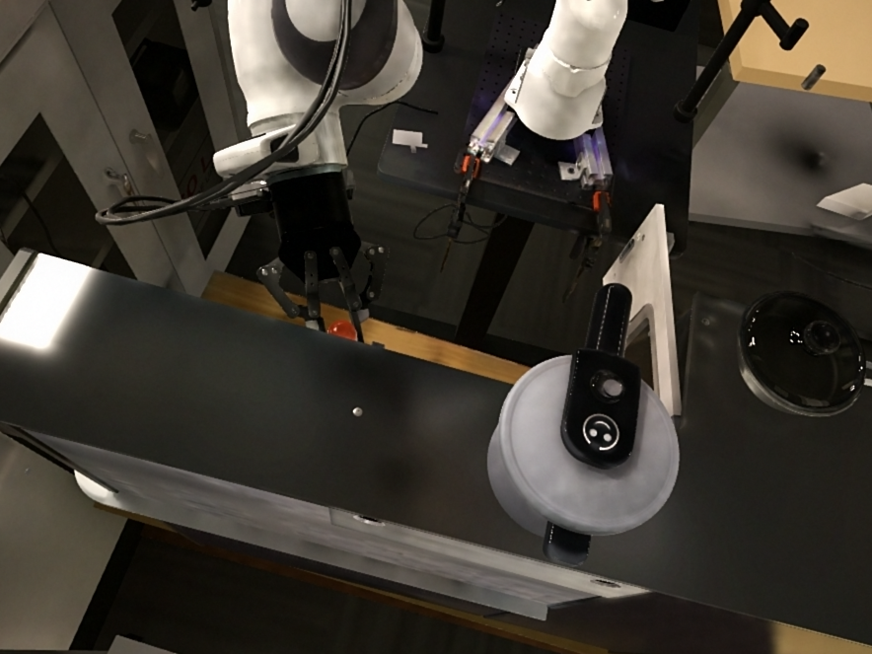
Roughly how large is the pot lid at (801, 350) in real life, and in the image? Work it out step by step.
Real size ≈ 12.1 cm
Opposite edges: (752, 301), (852, 402)
Size in the image = √((852 − 752)² + (402 − 301)²) = 142 px
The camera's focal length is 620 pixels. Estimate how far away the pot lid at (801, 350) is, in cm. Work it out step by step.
Distance = focal length × real size ÷ size in the image = 620 × 12.1 ÷ 142 = 52.8 cm
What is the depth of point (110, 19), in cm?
106.1
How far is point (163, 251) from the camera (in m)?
1.475
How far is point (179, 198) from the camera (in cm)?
148.0
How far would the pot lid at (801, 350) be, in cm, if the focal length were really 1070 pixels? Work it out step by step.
Distance = focal length × real size ÷ size in the image = 1070 × 12.1 ÷ 142 = 91.2 cm
